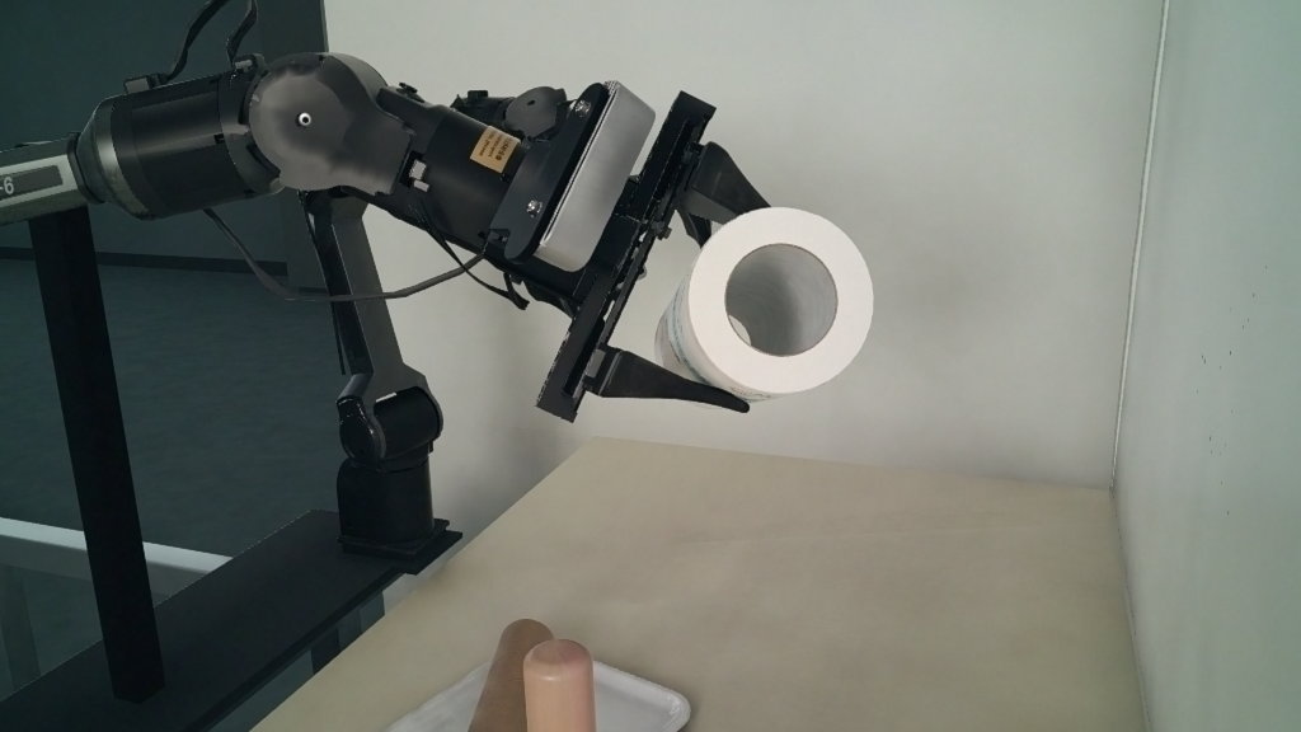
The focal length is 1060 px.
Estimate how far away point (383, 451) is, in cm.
106.5
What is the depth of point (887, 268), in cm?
135.2
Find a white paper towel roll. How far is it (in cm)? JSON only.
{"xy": [745, 264], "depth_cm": 49.1}
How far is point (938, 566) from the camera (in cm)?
114.4
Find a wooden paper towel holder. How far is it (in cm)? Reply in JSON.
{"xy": [550, 705], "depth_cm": 38.0}
